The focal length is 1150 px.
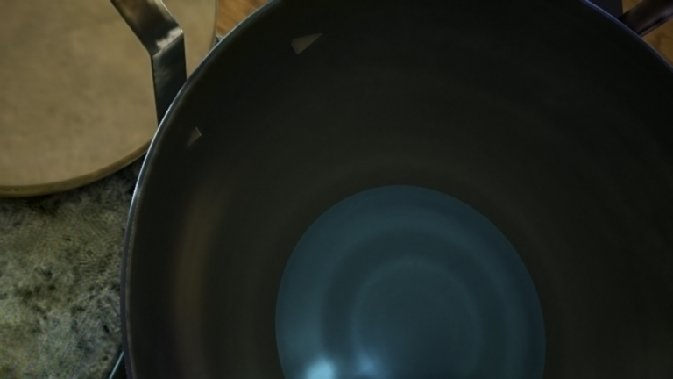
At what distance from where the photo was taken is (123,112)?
0.471 m

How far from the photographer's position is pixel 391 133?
48.0 cm

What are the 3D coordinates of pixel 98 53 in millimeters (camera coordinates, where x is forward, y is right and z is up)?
(473, -98, 56)

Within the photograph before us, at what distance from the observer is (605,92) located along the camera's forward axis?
19.03 inches

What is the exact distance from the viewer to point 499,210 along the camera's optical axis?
495 millimetres

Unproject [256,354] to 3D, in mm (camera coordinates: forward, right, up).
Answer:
(437, -30, -63)

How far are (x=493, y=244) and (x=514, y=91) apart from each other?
0.214 ft

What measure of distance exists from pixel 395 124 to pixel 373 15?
0.051m

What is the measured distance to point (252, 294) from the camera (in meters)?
0.442

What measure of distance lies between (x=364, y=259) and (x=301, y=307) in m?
0.035

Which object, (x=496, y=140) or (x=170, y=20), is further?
(x=496, y=140)

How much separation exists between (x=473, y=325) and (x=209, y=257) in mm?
117

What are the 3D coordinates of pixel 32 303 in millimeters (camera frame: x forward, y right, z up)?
(449, -118, -44)

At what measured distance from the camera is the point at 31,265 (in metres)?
0.453

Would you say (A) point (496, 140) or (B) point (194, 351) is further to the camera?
(A) point (496, 140)

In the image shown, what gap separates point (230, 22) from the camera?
1.553 meters

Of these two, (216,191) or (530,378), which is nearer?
(216,191)

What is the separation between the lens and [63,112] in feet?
1.513

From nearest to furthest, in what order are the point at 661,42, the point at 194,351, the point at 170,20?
the point at 170,20, the point at 194,351, the point at 661,42

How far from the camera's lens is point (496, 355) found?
47.6 cm

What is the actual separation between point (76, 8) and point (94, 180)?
0.237ft

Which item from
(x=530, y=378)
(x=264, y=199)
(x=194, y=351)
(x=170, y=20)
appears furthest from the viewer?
(x=530, y=378)

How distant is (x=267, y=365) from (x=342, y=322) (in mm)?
35
